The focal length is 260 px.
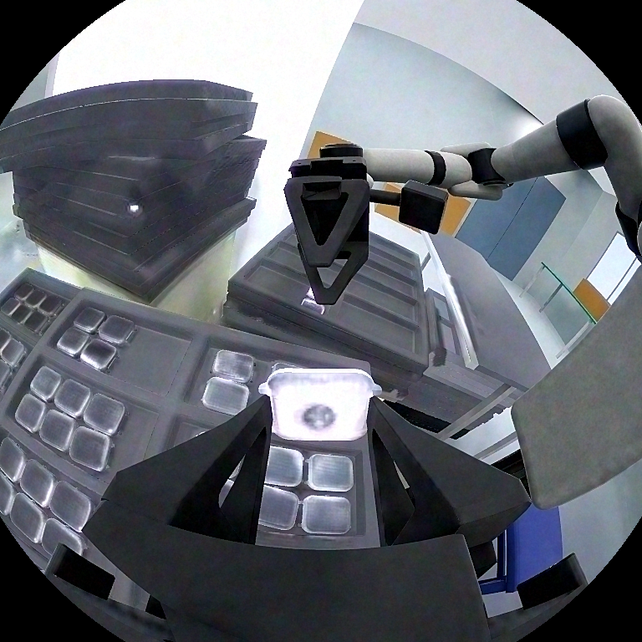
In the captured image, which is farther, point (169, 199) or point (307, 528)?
point (169, 199)

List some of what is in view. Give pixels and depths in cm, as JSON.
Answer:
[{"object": "grey rounded square", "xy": [90, 501], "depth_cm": 11.7}]

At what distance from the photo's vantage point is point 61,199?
24.6cm

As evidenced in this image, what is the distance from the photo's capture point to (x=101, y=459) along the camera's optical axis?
0.15m

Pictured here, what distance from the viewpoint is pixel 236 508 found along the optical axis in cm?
7.3

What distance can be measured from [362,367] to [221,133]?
15.80 inches

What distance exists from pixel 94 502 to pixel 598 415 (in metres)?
0.49

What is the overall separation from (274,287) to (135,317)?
0.30 metres

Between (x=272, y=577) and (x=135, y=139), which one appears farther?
(x=135, y=139)

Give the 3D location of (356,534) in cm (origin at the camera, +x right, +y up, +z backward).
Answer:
(3.3, -20.0, -18.4)

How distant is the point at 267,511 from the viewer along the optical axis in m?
0.17

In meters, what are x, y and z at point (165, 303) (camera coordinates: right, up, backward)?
(-0.325, 0.038, -0.476)

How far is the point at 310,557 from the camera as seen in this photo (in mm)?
27

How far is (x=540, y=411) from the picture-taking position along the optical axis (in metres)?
0.23

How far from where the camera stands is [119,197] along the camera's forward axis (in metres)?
0.24

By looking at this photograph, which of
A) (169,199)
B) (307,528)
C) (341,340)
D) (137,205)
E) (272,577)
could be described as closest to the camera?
(272,577)

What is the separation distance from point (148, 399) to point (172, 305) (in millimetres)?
367

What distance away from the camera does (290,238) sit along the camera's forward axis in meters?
0.69
